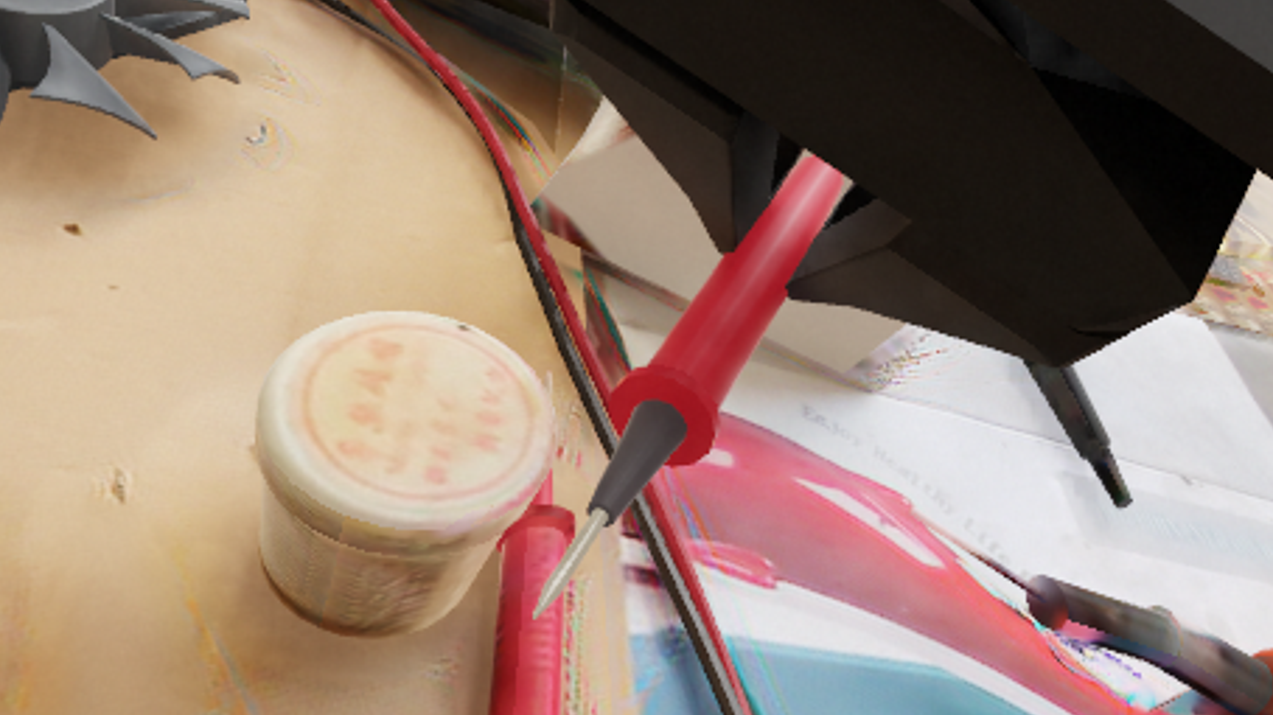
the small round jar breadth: 4.0 centimetres
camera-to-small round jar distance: 15.1 centimetres
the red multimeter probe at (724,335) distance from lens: 12.6 centimetres
